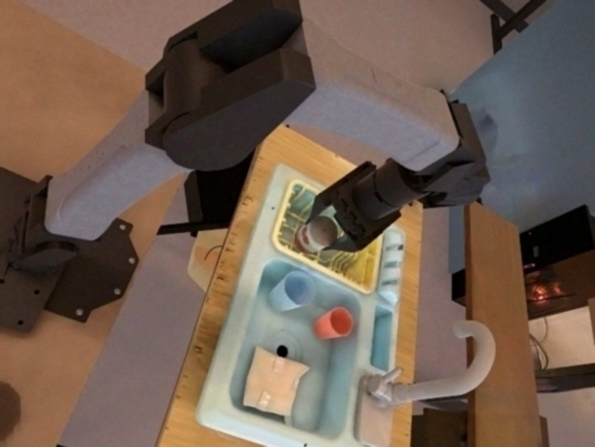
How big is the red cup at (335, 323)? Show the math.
Actual size ≈ 5.9 cm
Endpoints: (318, 336), (350, 314)
Size in the image = √((350 − 318)² + (336 − 314)²) = 39 px
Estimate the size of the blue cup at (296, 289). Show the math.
Actual size ≈ 7.2 cm
Endpoints: (276, 311), (309, 277)
Size in the image = √((309 − 276)² + (311 − 277)²) = 47 px
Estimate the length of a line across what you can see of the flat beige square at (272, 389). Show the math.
Actual size ≈ 7.1 cm
Endpoints: (266, 411), (282, 357)
Size in the image = √((282 − 266)² + (411 − 357)²) = 56 px
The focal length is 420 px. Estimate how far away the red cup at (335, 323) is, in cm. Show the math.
Depth = focal length × actual size ÷ size in the image = 420 × 5.9 ÷ 39 = 63.5 cm
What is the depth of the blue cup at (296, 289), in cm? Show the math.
Depth = focal length × actual size ÷ size in the image = 420 × 7.2 ÷ 47 = 64.3 cm
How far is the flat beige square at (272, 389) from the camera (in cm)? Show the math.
Depth = focal length × actual size ÷ size in the image = 420 × 7.1 ÷ 56 = 53.2 cm
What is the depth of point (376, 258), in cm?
68.1
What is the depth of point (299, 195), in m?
0.670
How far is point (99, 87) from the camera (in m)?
0.710
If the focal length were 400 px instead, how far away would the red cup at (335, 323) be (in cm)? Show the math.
Depth = focal length × actual size ÷ size in the image = 400 × 5.9 ÷ 39 = 60.5 cm
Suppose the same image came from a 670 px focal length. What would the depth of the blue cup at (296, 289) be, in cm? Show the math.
Depth = focal length × actual size ÷ size in the image = 670 × 7.2 ÷ 47 = 102.6 cm
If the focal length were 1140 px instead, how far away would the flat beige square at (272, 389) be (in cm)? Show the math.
Depth = focal length × actual size ÷ size in the image = 1140 × 7.1 ÷ 56 = 144.5 cm
